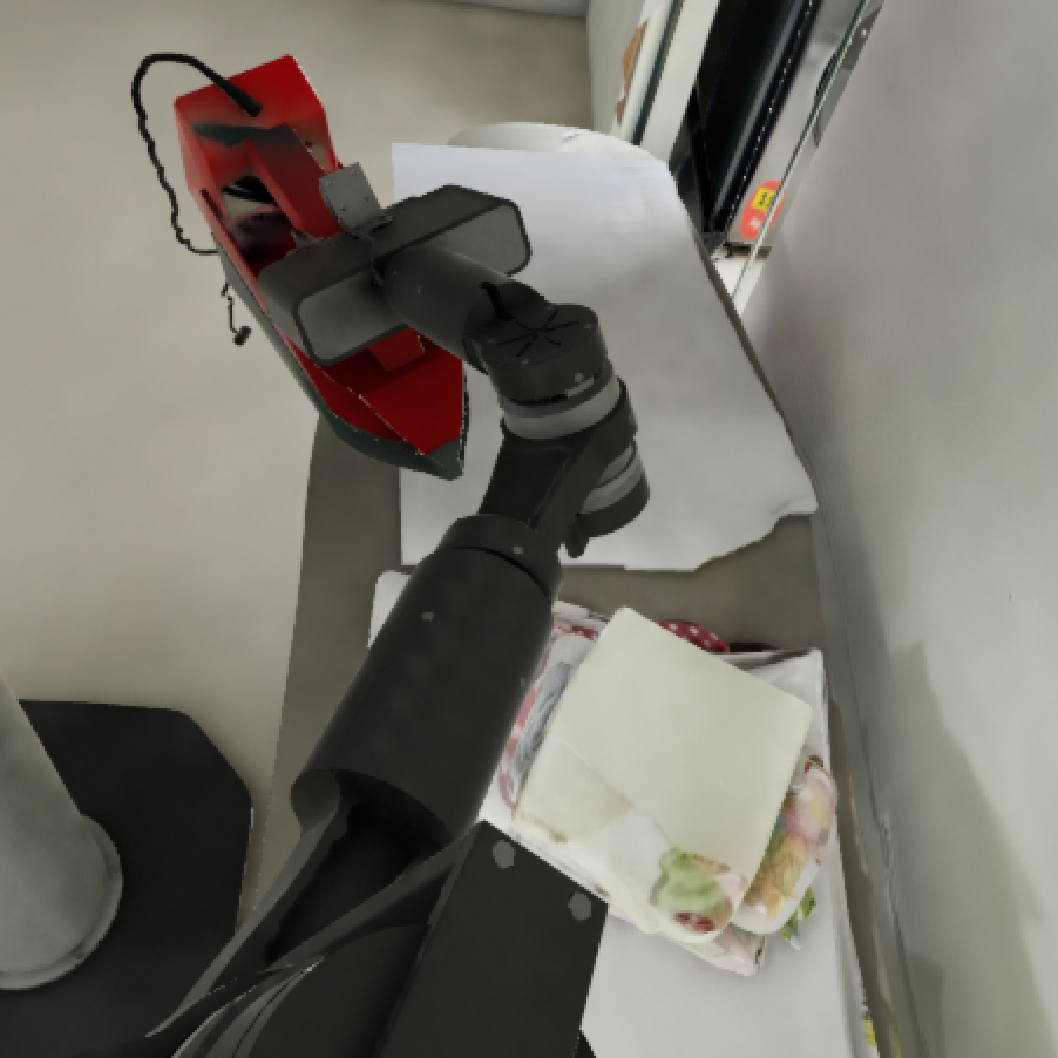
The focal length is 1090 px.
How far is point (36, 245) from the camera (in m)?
2.081
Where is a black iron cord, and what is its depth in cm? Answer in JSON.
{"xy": [233, 95], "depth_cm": 74.3}
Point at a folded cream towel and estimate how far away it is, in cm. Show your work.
Location: (693, 805)
Edges: (603, 886), (724, 661)
Span in pixels = √((724 - 603)² + (886 - 661)²) = 255 px
Physical span ≈ 15.4 cm
Distance from the camera = focal length · physical span / span in pixels = 1090 · 15.4 / 255 = 65.8 cm
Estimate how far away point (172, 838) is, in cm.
144.7
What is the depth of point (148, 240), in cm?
212.8
